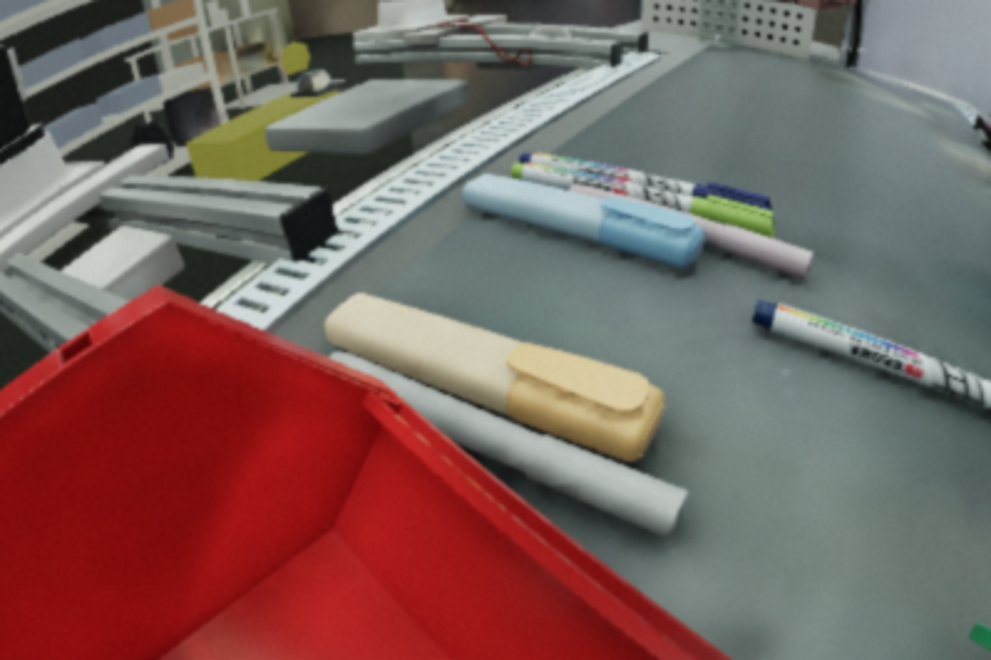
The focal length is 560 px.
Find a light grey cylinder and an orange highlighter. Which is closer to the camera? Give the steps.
Light grey cylinder: pixel (584, 467), depth ≈ 13.8 cm
Orange highlighter: pixel (475, 373), depth ≈ 16.1 cm
Compare the depths: 13.8 < 16.1
Answer: light grey cylinder
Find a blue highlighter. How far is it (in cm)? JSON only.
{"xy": [619, 231], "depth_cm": 22.4}
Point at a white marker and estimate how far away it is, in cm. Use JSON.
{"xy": [959, 380], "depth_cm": 16.3}
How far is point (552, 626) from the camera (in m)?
0.104
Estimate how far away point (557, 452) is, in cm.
14.2
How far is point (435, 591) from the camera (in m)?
0.118
